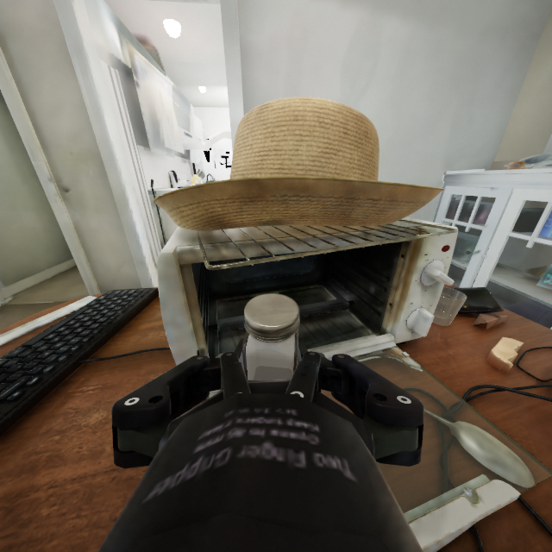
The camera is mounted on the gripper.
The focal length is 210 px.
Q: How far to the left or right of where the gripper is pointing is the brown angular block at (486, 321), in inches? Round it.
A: For the brown angular block at (486, 321): 15 in to the right.
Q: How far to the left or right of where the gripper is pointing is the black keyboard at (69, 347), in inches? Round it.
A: For the black keyboard at (69, 347): 13 in to the left.
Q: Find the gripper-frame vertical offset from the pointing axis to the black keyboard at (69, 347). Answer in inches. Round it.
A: In the end effector's frame, the vertical correction needed to align with the black keyboard at (69, 347) is 2 in down.
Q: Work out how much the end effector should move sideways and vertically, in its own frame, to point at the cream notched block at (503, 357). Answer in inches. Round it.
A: Aligning the claw with the cream notched block at (503, 357) in gripper coordinates takes 13 in to the right and 2 in down.
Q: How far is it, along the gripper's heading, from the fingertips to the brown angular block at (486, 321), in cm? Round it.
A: About 18 cm.
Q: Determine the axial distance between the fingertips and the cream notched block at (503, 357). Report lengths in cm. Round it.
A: Around 11 cm to go.
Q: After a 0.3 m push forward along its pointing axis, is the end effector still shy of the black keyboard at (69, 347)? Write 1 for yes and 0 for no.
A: 0
